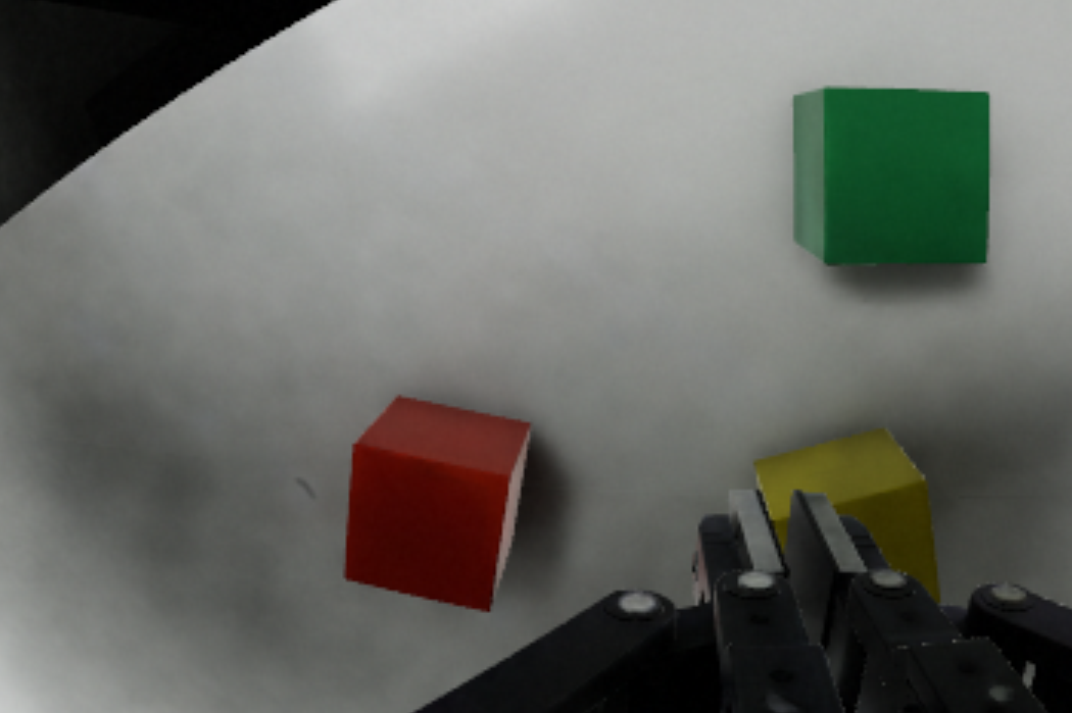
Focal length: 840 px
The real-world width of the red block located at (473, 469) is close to 5 cm.
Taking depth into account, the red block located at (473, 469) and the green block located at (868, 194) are 14 cm apart.
